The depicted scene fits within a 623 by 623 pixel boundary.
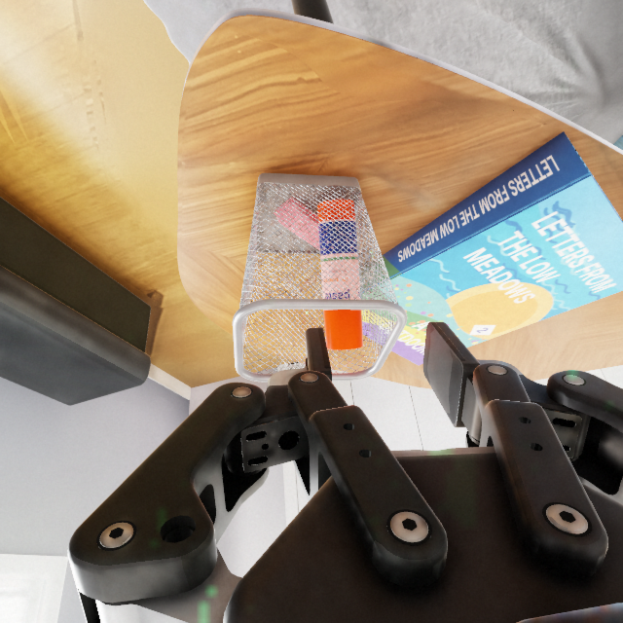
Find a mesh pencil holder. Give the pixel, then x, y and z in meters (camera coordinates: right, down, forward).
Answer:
[319, 190], at (0.006, -0.084, 0.312)

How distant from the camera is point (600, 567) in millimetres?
69

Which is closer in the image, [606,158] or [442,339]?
[442,339]

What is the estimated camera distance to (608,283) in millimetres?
379

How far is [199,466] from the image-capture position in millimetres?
94

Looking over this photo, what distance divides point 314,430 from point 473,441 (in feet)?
0.189

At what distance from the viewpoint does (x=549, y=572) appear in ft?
0.229

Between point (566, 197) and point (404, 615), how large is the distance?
296mm

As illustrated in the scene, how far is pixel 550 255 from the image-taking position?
0.342 meters

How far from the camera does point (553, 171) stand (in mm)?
293

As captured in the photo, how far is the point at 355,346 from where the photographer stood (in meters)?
0.317

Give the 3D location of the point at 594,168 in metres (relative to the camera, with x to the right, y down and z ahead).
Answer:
(0.211, -0.107, 0.335)

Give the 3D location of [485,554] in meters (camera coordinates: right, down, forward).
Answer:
(0.028, 0.040, 0.073)

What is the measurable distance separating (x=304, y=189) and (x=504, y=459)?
0.869 ft

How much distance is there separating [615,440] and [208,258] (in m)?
0.333

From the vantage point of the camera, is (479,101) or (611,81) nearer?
(479,101)

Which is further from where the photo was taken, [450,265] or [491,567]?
[450,265]

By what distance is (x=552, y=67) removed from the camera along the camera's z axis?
0.746 metres
